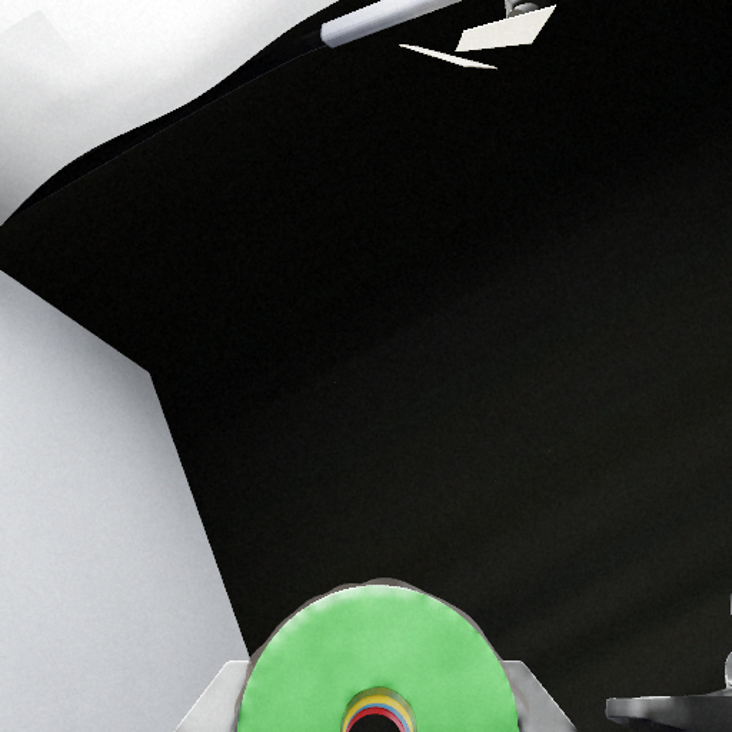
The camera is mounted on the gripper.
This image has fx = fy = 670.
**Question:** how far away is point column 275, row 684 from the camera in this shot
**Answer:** About 0.102 meters

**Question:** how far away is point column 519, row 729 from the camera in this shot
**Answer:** About 0.098 meters

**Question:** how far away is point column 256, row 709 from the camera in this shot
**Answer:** About 0.100 meters

